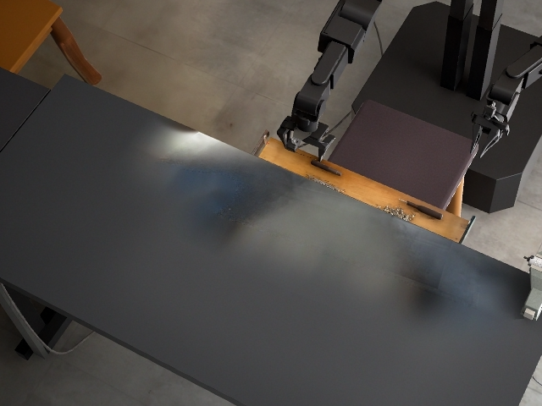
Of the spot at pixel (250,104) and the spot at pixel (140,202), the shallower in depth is the spot at pixel (140,202).
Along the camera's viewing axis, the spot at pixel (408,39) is 352 cm out.
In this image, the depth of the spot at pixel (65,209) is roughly 259 cm.
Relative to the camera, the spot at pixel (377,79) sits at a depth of 344 cm.
